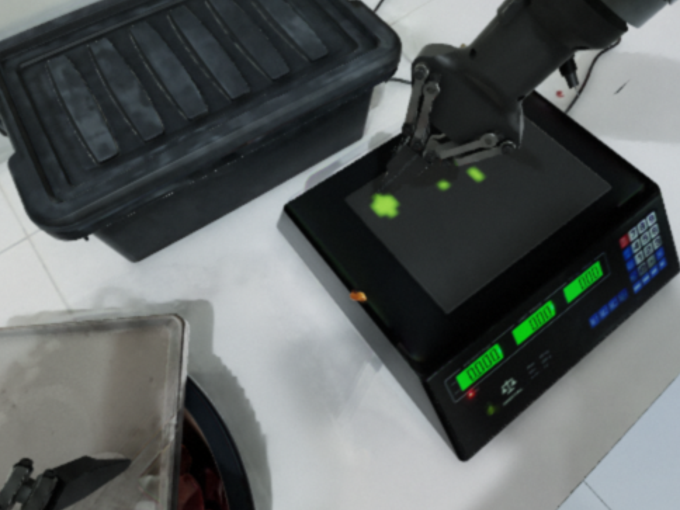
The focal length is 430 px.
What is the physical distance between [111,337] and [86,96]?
0.878 ft

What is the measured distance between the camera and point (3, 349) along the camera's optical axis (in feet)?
1.154

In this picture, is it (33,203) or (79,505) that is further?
(33,203)

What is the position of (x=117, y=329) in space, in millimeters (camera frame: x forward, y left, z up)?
(359, 189, -63)

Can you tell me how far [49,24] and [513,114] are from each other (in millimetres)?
519

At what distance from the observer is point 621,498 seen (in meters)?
1.179

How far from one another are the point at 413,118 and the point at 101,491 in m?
0.349

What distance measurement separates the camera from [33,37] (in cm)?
48.2

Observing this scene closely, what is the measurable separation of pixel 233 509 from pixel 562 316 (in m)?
0.346

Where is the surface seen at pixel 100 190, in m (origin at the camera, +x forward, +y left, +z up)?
(0.392, 0.221, 0.059)

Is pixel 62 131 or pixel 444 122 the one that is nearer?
pixel 444 122

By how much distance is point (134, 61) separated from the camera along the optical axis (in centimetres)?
48.0

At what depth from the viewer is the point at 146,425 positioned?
0.326m

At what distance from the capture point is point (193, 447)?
1.410 ft

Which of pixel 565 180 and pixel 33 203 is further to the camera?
pixel 565 180

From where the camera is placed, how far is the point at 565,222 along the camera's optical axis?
442 millimetres

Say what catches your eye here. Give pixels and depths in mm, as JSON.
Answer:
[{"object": "black box lid", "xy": [186, 49], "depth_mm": 487}, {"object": "black storage box", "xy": [290, 148], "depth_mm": 515}]

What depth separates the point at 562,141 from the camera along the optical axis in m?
0.491
